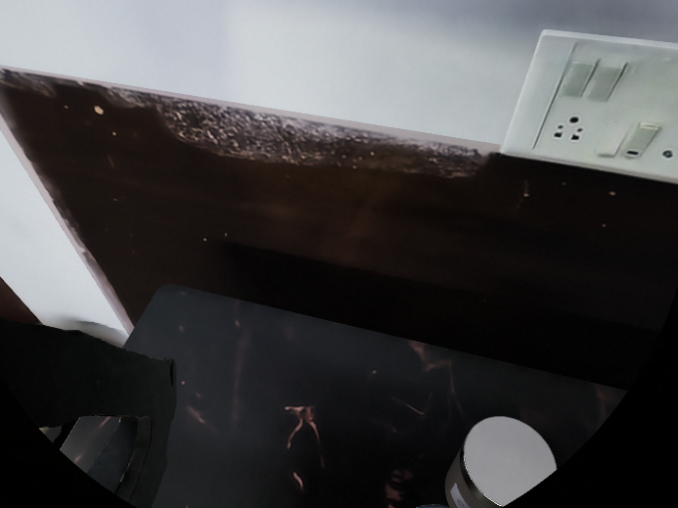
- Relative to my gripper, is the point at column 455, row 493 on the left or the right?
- Right!
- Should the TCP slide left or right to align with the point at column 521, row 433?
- I'm going with right.
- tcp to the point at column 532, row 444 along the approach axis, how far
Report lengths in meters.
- 0.326 m.
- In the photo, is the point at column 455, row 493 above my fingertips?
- No.
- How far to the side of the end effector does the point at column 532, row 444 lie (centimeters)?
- Looks like 17.1 cm to the right.
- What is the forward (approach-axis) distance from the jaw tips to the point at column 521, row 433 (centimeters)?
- It's 33.3 cm.
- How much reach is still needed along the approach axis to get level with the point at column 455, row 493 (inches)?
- 14.0 in ahead.
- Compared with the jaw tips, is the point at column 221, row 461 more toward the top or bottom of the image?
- The point at column 221, row 461 is closer to the bottom edge than the jaw tips.
